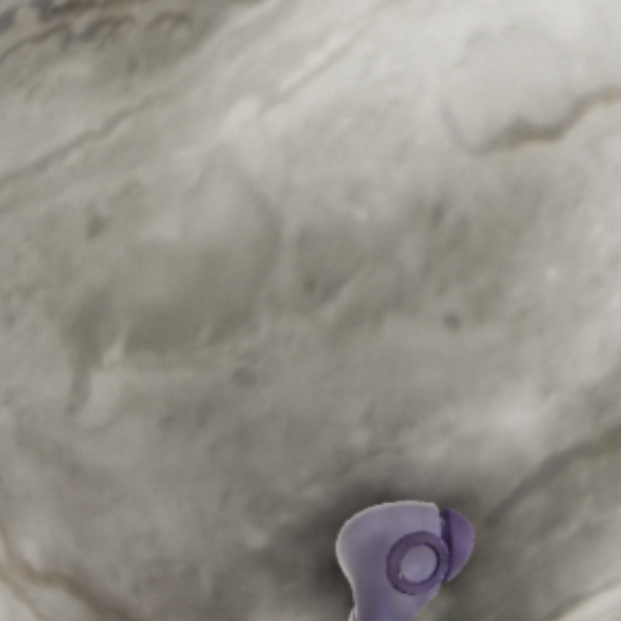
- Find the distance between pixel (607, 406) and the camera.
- 6.7 centimetres.
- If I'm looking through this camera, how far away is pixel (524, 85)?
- 6.5 centimetres.
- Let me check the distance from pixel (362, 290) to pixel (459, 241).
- 1.3 centimetres.
